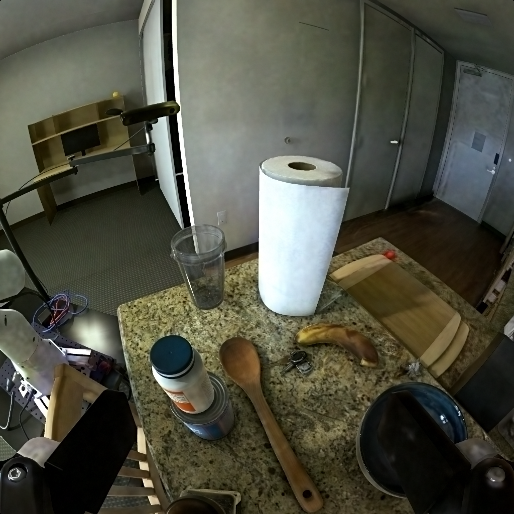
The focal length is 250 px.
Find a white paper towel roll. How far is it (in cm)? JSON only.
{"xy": [288, 270], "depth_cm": 42.7}
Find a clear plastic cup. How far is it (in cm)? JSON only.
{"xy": [199, 267], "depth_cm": 42.6}
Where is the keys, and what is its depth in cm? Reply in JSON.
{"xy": [306, 368], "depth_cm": 40.3}
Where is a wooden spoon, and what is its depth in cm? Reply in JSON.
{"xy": [243, 364], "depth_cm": 40.4}
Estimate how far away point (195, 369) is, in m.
0.20
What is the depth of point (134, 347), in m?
0.43
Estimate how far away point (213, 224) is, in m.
1.91
